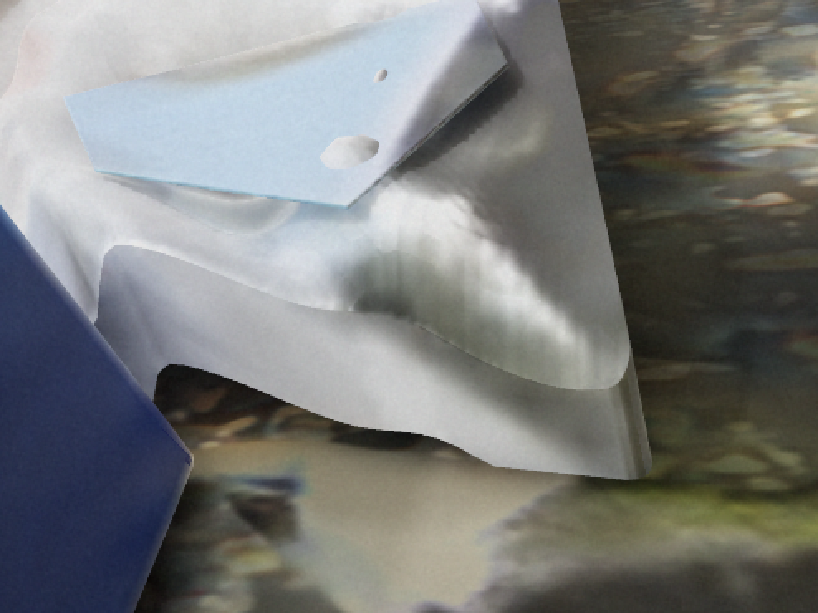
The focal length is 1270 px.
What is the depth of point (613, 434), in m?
0.196
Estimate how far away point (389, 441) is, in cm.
21.9
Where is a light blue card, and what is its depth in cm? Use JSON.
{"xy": [214, 139], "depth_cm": 22.1}
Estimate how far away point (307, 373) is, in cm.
20.9
